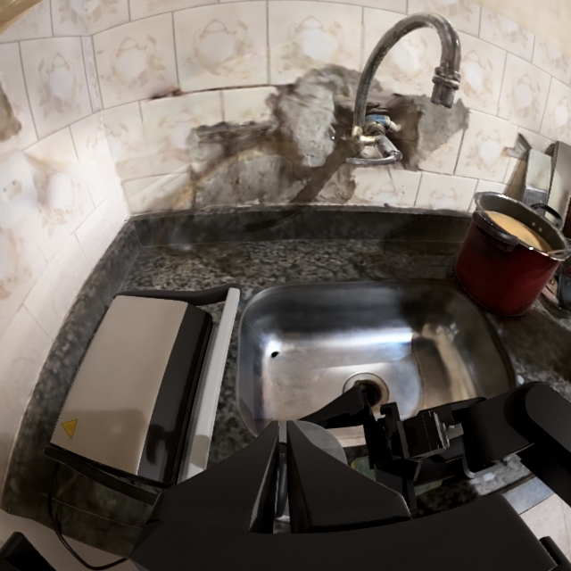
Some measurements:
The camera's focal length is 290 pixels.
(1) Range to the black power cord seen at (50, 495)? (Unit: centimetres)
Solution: 20.0 centimeters
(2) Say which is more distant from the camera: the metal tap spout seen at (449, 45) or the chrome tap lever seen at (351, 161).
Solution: The chrome tap lever
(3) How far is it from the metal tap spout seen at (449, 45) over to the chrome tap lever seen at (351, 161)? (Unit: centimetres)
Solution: 23.3 centimeters
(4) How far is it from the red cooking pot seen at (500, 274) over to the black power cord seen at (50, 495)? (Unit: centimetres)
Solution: 75.7 centimeters
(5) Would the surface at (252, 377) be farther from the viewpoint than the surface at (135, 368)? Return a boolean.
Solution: True
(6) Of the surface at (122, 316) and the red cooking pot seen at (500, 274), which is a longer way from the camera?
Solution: The red cooking pot seen at (500, 274)
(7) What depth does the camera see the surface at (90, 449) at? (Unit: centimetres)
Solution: 21.1 centimeters
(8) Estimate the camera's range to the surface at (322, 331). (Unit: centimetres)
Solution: 59.5 centimeters
